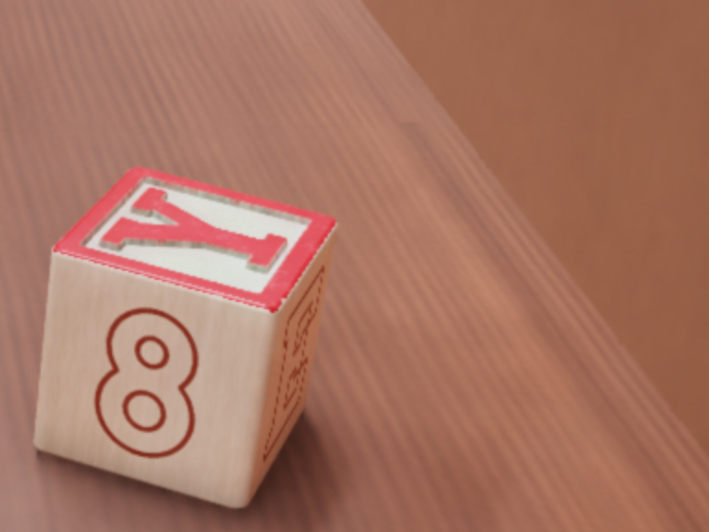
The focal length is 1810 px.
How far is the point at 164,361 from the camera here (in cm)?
22.2

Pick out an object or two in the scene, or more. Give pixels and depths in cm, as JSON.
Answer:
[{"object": "white cube", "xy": [139, 350], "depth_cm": 22.2}]

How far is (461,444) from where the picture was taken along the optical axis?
253mm

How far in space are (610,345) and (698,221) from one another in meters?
0.030

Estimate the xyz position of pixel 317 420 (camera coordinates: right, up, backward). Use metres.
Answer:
(-0.005, -0.022, -0.252)

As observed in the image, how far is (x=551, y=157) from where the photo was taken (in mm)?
315

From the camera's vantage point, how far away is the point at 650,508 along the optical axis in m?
0.247

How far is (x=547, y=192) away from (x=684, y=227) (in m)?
0.049

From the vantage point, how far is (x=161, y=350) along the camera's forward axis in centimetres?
22.1

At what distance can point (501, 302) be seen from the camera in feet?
0.964

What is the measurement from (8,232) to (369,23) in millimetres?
139

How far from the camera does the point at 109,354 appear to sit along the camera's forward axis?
223 millimetres

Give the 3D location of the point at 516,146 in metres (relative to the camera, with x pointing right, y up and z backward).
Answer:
(0.029, 0.021, -0.329)

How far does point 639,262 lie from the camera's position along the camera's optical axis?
28.3 cm

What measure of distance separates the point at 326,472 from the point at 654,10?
0.092 m
